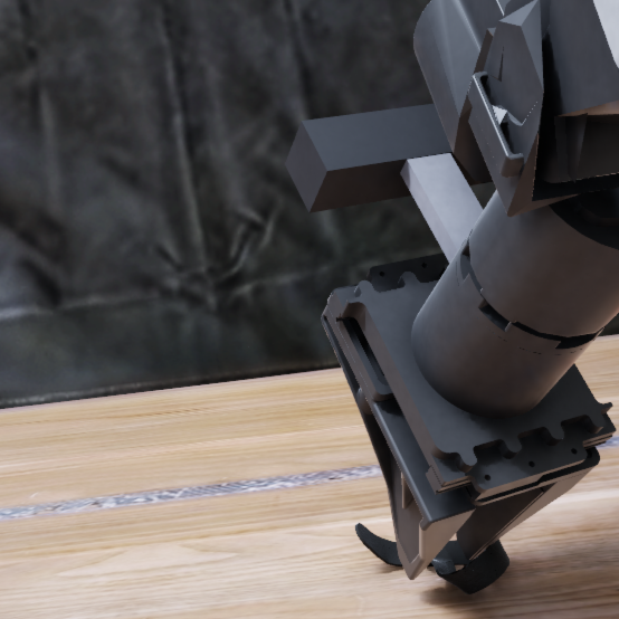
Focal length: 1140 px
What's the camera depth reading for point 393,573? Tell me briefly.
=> Roughly 52.0 centimetres from the viewpoint.
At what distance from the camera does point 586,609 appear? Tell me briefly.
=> About 46.2 centimetres from the camera.
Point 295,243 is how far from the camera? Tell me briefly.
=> About 90.4 centimetres.
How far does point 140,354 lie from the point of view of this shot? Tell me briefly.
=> Maybe 92.0 centimetres.
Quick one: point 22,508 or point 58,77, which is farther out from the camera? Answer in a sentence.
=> Point 58,77, it's more distant.
